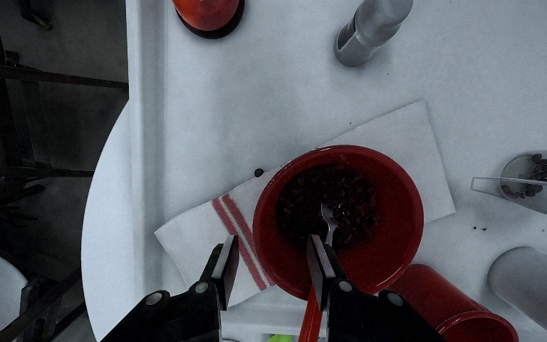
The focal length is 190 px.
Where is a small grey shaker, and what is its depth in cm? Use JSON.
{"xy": [389, 13], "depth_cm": 13.4}
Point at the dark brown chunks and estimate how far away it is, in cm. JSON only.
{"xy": [348, 219], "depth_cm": 21.5}
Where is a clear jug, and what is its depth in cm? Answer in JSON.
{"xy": [529, 181], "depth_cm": 16.8}
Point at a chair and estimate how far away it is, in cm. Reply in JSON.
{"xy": [28, 77], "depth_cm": 52.0}
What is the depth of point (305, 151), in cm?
22.4
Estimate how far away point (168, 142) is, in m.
0.22
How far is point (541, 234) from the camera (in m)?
0.25
